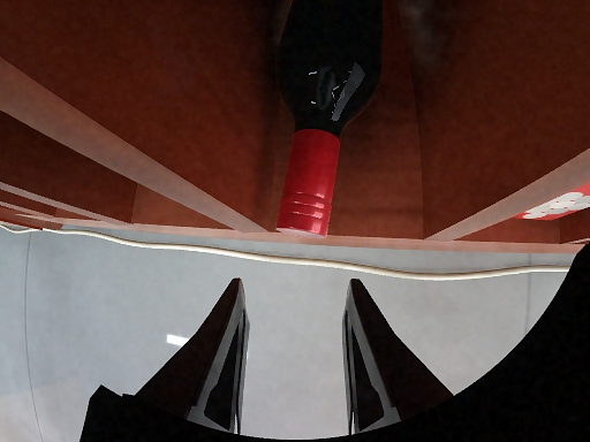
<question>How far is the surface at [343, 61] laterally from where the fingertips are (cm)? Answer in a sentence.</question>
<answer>Compared with the fingertips, the surface at [343, 61] sits off to the side by 2.7 centimetres right.</answer>
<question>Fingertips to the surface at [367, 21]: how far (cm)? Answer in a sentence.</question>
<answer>Measured at the fingertips, my distance to the surface at [367, 21] is 15.9 centimetres.</answer>
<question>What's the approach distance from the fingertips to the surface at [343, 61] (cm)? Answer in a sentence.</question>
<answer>Only counting the approach direction, the surface at [343, 61] is forward of the fingertip plane by 9.2 centimetres.</answer>
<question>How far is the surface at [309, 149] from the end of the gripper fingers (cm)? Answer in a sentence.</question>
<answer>Right now, the surface at [309, 149] is 7.2 centimetres from the gripper tips.</answer>
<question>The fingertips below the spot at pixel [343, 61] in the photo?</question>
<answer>Yes.</answer>
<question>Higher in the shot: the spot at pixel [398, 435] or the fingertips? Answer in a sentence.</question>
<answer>In the shot, the fingertips appear higher than the spot at pixel [398, 435].</answer>
